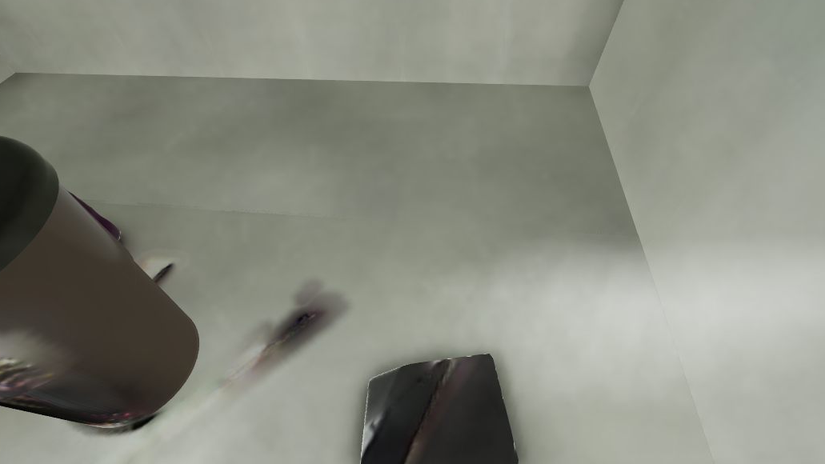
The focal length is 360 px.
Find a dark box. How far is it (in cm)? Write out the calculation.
Position in the image: (413, 441)
Endpoints: (362, 442), (506, 410)
Size in the image = √((506 - 362)² + (442 - 410)²) = 148 px
True size ≈ 7.6 cm
Depth = focal length · true size / size in the image = 360 · 7.6 / 148 = 18.5 cm
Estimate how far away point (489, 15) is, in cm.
36.1
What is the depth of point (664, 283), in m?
0.245
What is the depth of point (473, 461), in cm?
17.7
